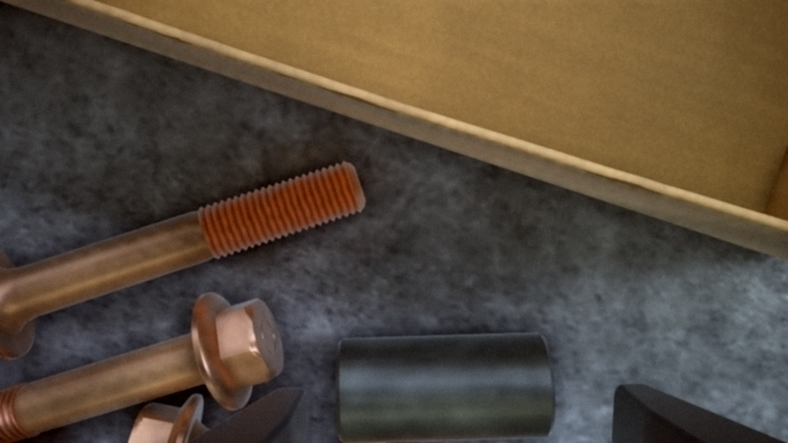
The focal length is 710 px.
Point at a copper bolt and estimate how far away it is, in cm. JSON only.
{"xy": [114, 263], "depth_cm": 11.9}
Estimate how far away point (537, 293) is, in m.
0.133
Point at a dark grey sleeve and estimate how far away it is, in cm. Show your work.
Location: (494, 401)
Endpoints: (335, 391), (554, 384)
Size in pixels = sqrt((554 - 335)^2 + (391 - 384)^2) = 219 px
Real size: about 3.6 cm
Depth = focal length * real size / size in pixels = 710 * 3.6 / 219 = 11.7 cm
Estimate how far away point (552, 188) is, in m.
0.131
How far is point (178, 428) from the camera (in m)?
0.117
